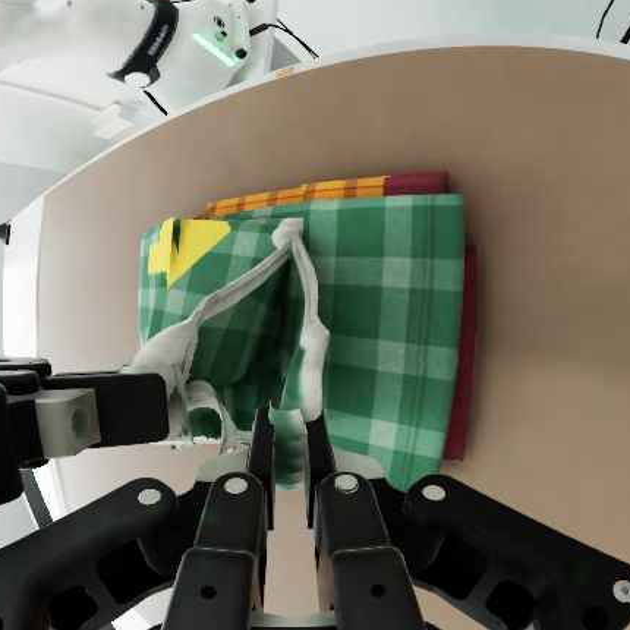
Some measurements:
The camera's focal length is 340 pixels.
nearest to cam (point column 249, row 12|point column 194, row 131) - point column 194, row 131
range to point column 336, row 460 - 3.3 inches
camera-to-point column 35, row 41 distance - 7.3 inches
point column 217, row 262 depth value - 7.4 inches
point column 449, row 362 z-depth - 5.8 inches
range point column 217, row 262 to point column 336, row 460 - 5.5 inches
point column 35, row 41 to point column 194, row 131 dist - 9.1 inches
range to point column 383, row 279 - 6.4 inches
